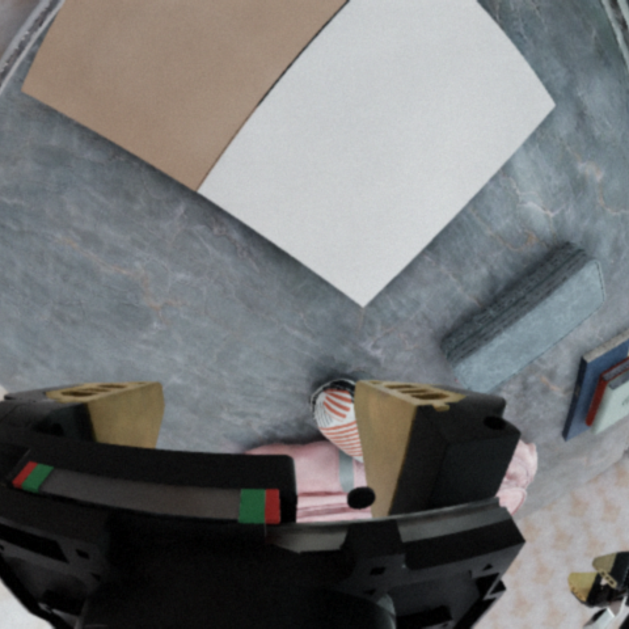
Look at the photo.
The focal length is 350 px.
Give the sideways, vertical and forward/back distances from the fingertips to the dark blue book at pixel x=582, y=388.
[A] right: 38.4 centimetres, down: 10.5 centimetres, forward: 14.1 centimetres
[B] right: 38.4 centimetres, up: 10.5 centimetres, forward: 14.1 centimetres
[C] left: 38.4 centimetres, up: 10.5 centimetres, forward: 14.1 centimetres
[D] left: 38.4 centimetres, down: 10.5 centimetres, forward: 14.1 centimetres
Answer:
[A]
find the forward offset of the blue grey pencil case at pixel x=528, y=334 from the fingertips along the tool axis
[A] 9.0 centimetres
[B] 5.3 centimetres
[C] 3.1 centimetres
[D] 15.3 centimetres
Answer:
[A]
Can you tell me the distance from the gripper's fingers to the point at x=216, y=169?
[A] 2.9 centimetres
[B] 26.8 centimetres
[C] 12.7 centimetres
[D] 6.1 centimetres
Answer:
[C]
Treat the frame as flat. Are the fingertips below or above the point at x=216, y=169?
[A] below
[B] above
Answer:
[A]
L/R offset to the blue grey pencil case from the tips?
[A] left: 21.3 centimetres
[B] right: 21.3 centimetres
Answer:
[B]
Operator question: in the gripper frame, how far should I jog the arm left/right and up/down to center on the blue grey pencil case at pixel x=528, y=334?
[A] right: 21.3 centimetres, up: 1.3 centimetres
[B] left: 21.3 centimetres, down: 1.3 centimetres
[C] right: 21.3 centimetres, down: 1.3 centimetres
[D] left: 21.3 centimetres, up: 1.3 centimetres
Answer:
[C]
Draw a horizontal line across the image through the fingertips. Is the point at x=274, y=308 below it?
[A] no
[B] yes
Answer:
[A]
